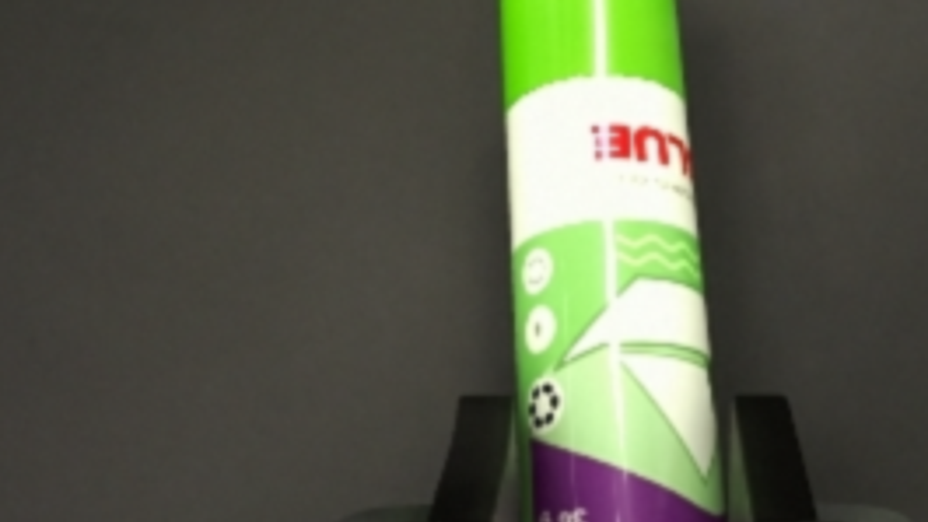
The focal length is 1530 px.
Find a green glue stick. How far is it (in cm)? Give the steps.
Location: (621, 141)
Edge pixels: (519, 414), (713, 396)
Size in the image = √((713 - 519)² + (414 - 396)²) = 195 px
Actual size ≈ 2.5 cm
Depth = focal length · actual size / size in the image = 1530 · 2.5 / 195 = 19.6 cm
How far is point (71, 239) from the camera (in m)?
0.244
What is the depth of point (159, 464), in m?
0.230
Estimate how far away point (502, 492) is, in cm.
17.4
